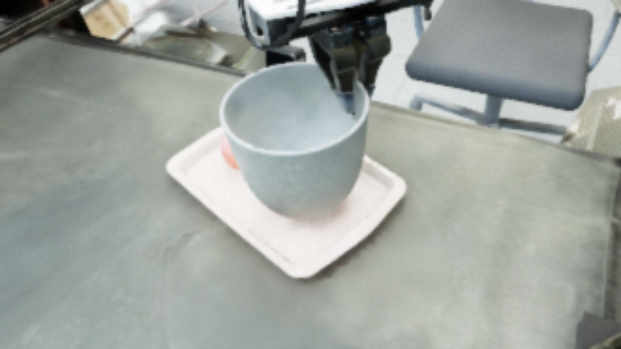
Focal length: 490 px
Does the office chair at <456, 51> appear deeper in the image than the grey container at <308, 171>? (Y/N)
Y.
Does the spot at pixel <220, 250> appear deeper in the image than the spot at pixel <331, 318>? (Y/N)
Y.
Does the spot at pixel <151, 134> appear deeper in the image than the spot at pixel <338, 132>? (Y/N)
Y.
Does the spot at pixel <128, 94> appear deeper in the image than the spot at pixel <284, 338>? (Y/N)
Y.
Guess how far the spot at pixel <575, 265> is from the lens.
About 40.4 centimetres.
